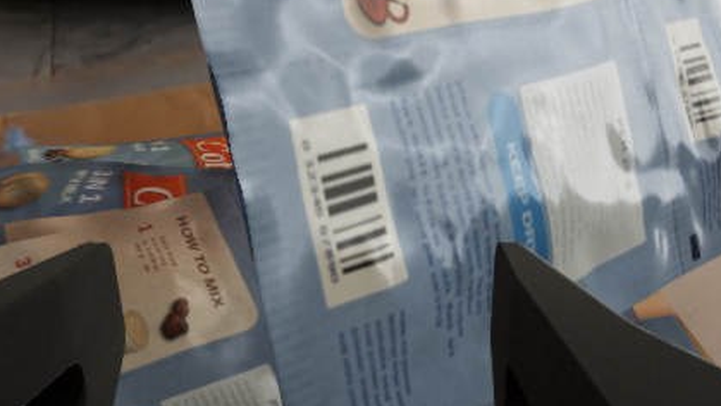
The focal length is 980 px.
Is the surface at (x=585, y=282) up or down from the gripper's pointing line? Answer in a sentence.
For pointing at the surface at (x=585, y=282), the required vertical shift in the gripper frame is down.
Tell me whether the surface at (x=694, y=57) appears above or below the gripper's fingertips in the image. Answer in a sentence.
The surface at (x=694, y=57) appears above the gripper's fingertips in the image.
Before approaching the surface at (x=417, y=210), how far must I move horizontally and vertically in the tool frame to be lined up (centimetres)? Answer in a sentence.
To center the surface at (x=417, y=210) on the tool axis, the gripper moves 1.4 centimetres right and 2.6 centimetres down.
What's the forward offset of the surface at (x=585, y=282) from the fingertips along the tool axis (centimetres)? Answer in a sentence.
In the gripper's forward direction, the gap from the tips to the surface at (x=585, y=282) measures 8.4 centimetres.
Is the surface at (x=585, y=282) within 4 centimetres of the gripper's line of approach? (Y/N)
N.
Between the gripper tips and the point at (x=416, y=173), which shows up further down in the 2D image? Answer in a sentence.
In the 2D image, the gripper tips appear further down.
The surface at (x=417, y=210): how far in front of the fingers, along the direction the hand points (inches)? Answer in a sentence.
Measured along the approach axis, the fingertips are short of the surface at (x=417, y=210) by 2.3 inches.
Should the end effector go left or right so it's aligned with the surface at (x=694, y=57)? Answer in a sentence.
The surface at (x=694, y=57) lies to the gripper's right.
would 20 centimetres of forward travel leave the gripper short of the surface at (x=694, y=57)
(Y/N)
N.
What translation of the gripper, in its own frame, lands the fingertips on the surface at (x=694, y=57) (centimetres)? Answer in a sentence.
Measured from the fingertips in the tool frame, the surface at (x=694, y=57) lies 8.8 centimetres right, 3.1 centimetres down and 14.6 centimetres forward.
